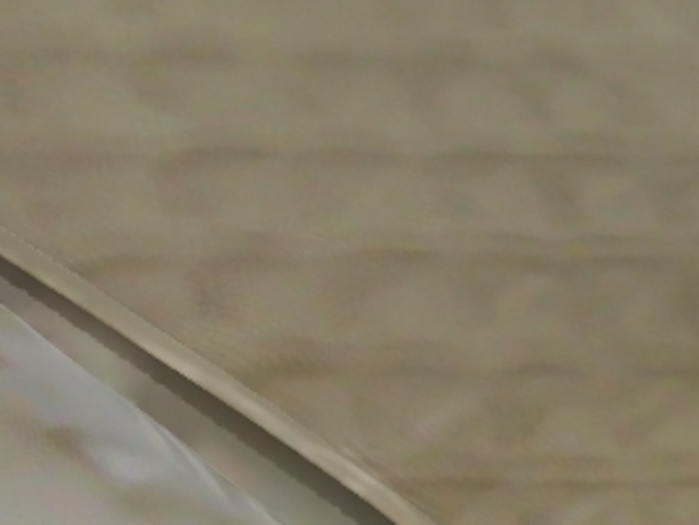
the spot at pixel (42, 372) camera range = 73.0 centimetres
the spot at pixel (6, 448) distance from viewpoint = 69.5 centimetres
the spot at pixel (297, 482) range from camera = 77.5 centimetres
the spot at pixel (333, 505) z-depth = 77.4 centimetres
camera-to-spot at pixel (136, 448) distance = 73.0 centimetres
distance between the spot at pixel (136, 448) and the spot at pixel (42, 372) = 2.6 centimetres
